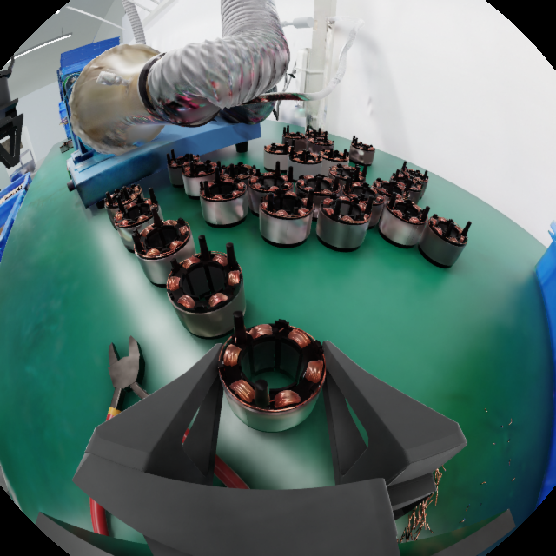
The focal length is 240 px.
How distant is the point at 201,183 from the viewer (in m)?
0.221

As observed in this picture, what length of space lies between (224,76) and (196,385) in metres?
0.201

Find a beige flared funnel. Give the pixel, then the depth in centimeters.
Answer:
(121,102), 17.6 centimeters

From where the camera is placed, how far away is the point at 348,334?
0.158m

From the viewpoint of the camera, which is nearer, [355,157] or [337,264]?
[337,264]

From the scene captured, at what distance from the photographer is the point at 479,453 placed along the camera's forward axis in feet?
0.286

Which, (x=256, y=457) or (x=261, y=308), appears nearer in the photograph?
(x=256, y=457)

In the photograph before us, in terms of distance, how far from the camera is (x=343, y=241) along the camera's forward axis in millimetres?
205

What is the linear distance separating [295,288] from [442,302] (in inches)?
5.29

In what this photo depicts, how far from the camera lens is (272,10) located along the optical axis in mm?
146

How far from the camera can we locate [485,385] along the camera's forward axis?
4.80 inches

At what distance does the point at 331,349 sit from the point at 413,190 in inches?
10.42

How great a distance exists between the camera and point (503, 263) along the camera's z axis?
22.5 cm

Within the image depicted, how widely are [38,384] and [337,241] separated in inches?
11.24

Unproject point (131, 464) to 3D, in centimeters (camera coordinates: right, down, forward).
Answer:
(-3.1, 4.0, 3.3)

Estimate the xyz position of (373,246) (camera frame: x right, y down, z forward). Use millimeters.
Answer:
(97, -32, 226)

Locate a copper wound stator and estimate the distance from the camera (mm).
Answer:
(309,368), 98 mm

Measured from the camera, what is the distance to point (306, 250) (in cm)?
21.6

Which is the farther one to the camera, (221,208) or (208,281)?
(221,208)
